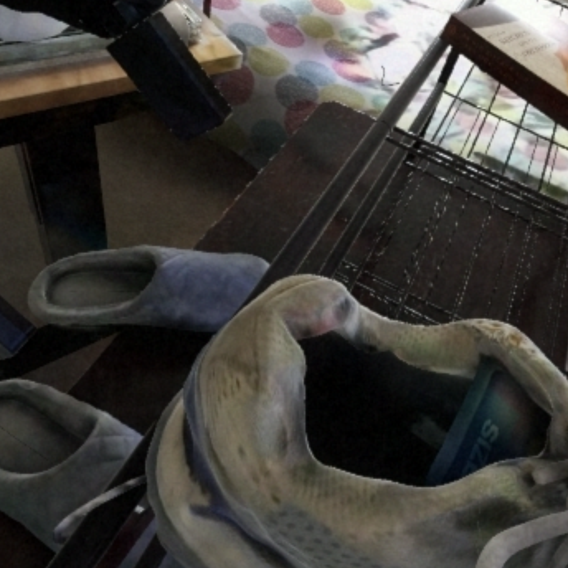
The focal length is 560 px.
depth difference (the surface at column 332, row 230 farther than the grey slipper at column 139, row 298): 19 cm
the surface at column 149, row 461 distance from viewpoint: 23 cm
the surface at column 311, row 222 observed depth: 33 cm
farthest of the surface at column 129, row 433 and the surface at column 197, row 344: the surface at column 197, row 344
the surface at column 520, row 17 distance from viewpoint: 50 cm
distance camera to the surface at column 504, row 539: 12 cm
